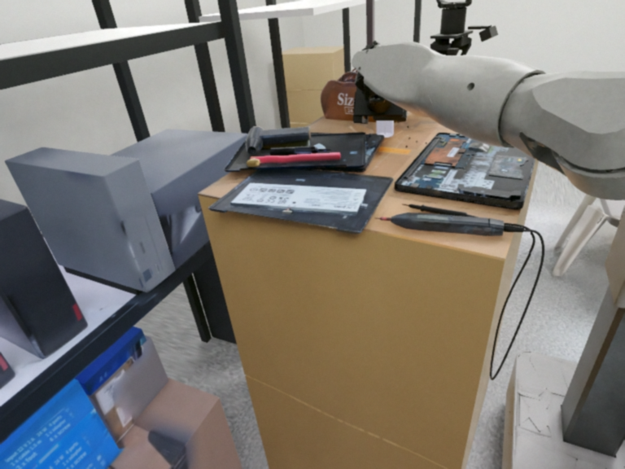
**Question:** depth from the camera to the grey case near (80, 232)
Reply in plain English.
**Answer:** By my estimate, the grey case near (80, 232) is 32 in from the camera.

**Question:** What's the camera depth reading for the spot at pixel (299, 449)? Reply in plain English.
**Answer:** From where the picture was taken, the spot at pixel (299, 449) is about 43 in away.

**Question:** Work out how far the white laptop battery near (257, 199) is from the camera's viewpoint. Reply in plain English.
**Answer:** Along the camera's viewing axis, the white laptop battery near (257, 199) is 28 in out.

